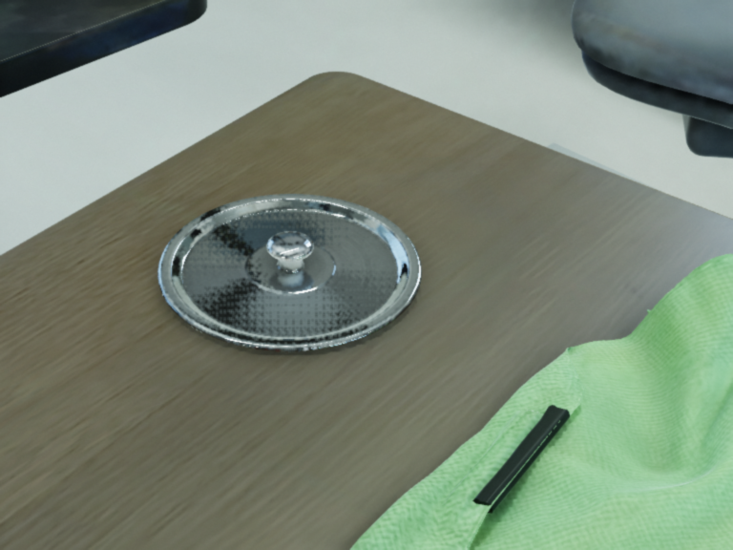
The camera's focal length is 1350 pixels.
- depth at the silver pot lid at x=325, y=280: 500 mm
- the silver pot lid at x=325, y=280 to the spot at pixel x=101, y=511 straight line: 132 mm
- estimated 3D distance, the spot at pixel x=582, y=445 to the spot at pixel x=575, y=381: 33 mm
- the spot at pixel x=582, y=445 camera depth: 418 mm
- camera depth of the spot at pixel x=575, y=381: 446 mm
